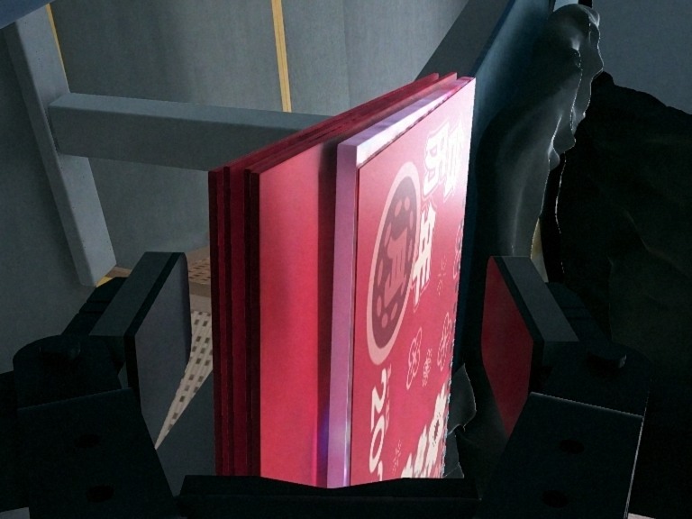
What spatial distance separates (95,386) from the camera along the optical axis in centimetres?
10.2

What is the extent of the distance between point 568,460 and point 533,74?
0.365 metres

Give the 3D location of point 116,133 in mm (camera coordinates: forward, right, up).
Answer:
(1171, -326, 179)

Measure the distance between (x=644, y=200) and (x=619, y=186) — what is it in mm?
33

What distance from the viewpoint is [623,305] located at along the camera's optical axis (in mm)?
615

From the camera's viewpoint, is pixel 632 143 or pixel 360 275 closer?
pixel 360 275

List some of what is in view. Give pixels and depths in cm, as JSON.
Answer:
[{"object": "red spiral calendar", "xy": [328, 244], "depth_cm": 18.0}]

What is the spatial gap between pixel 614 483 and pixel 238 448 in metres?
0.100

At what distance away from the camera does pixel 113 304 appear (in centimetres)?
12.7

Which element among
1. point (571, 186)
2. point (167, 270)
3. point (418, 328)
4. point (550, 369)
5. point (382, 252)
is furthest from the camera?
point (571, 186)

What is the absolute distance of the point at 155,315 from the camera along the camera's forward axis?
0.422 ft

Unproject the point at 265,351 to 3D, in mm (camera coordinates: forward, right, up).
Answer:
(153, -15, -17)

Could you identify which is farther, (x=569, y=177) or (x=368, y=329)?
(x=569, y=177)

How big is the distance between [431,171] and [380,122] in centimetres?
4.6

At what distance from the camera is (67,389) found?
0.101m

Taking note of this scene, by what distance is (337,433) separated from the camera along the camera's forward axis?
19.0 centimetres

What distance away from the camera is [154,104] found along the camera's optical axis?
1.164 metres

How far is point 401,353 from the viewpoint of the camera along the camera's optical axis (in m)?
0.231
